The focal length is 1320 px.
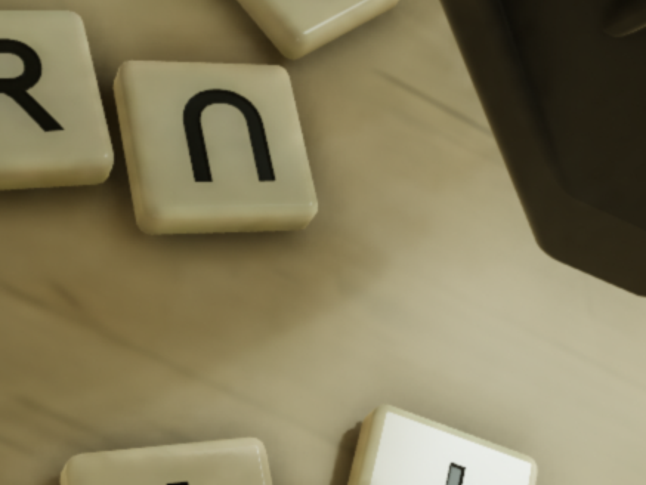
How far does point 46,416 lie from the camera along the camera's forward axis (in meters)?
0.128

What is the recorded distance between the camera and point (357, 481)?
0.130 m

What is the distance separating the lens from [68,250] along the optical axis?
0.136 meters

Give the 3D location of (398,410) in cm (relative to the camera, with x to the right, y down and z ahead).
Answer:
(0.8, 1.7, 13.5)

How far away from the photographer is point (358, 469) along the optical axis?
0.431ft

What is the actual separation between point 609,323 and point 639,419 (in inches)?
0.48

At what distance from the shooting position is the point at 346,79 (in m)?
0.158

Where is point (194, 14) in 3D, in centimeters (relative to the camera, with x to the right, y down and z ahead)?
(-1.5, -2.6, 15.5)

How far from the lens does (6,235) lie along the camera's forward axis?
0.135 meters

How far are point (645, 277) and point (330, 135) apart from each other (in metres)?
0.053

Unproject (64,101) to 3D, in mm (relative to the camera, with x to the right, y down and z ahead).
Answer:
(-26, -14, 138)

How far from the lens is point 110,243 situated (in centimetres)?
13.8

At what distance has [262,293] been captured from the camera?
0.141 m

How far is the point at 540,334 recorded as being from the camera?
0.151 m
